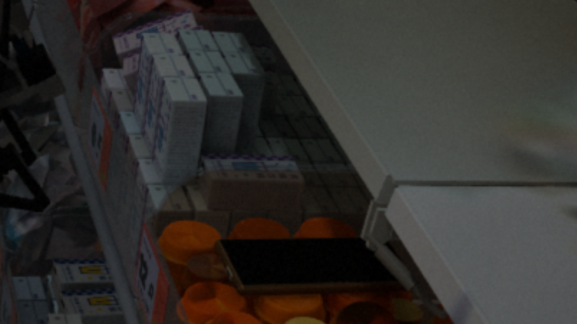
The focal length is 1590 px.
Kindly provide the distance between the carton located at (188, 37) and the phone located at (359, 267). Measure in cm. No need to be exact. 34 cm
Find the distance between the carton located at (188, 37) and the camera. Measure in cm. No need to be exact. 155 cm
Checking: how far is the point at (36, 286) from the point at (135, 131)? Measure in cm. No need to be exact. 29 cm
